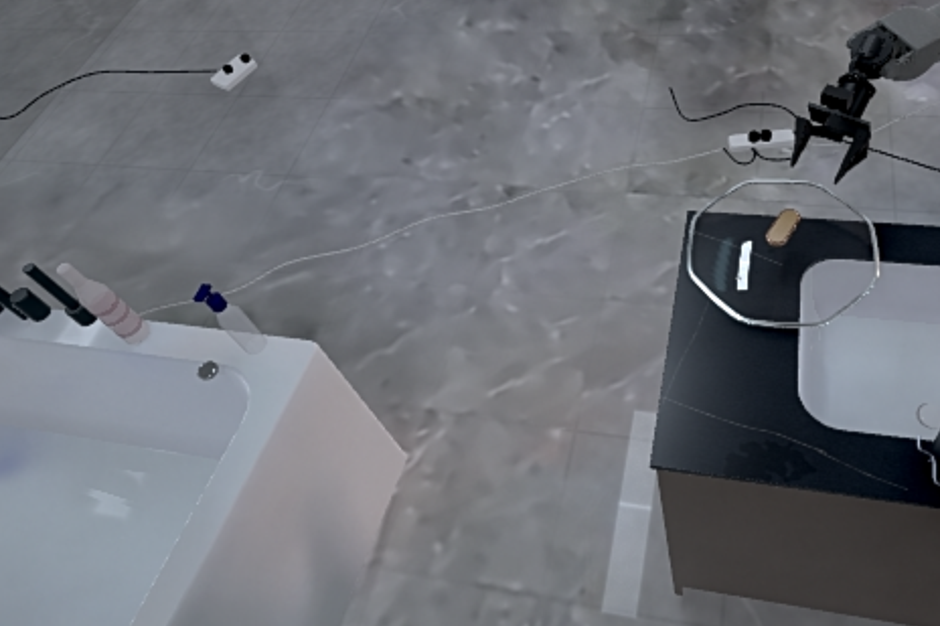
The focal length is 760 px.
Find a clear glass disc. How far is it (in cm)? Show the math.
Position in the image: (809, 260)
Endpoints: (687, 254), (878, 254)
Apparent size = 878 - 687 = 191 px
Physical size: about 30.7 cm
Distance from the camera = focal length * physical size / apparent size = 760 * 30.7 / 191 = 122.2 cm
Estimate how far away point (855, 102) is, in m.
1.22
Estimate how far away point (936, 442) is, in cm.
100.8
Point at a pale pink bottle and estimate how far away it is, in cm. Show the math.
Position in the image: (110, 313)
Endpoints: (58, 265), (144, 338)
Apparent size = sqrt((144 - 58)^2 + (338 - 265)^2) = 113 px
Physical size: about 23.5 cm
Distance from the camera = focal length * physical size / apparent size = 760 * 23.5 / 113 = 158.1 cm
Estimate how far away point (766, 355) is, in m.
1.17
